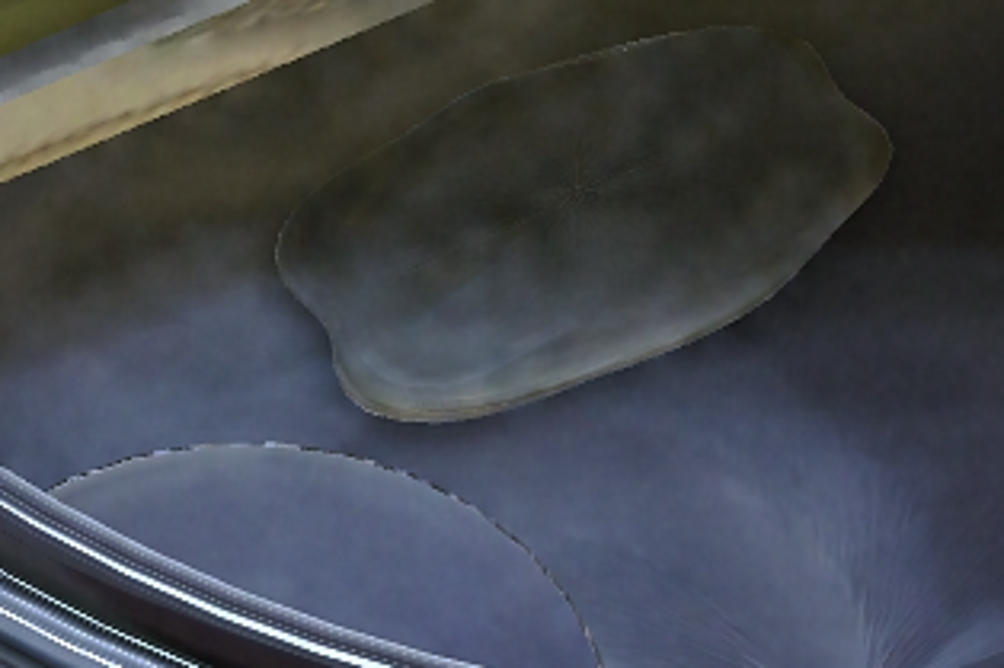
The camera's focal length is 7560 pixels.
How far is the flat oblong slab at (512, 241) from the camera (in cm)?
161.8
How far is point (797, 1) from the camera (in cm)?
161.3
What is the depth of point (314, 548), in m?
1.482
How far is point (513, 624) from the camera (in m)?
1.465
